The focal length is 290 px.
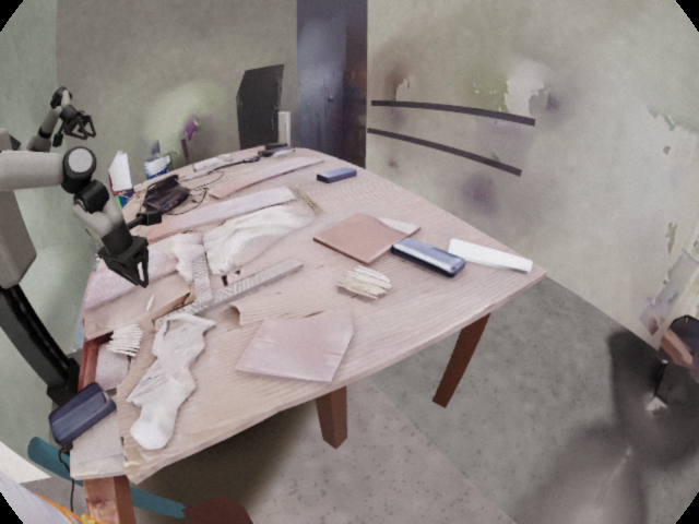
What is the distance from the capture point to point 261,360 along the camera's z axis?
1.297 ft

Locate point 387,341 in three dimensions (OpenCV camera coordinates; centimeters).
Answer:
(5.8, 12.2, 43.1)

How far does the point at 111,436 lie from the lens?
273 millimetres

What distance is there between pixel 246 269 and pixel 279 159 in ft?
2.698

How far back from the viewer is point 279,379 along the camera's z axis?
1.243ft

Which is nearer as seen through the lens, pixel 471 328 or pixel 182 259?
pixel 182 259

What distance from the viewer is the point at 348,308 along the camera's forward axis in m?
0.482

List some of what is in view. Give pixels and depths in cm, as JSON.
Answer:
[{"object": "pale pink board", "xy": [304, 336], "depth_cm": 43.3}, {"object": "white slab", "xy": [464, 248], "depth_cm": 61.0}, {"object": "dark blue power bank", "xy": [79, 408], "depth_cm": 27.5}, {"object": "long pinkish board", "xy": [230, 204], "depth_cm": 81.0}, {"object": "white wavy strip", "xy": [184, 334], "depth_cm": 43.2}]

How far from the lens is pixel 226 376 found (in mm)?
381

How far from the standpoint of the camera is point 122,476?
258 mm

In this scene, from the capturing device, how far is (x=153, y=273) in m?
0.546

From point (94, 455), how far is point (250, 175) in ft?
3.296

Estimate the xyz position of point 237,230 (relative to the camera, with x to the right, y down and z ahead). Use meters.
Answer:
(-0.260, -0.072, 0.634)

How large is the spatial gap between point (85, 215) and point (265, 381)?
0.398 metres

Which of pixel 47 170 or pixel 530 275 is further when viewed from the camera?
pixel 530 275

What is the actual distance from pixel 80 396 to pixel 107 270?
1.249ft

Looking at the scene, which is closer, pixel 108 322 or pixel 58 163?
pixel 58 163

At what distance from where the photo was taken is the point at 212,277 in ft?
1.839
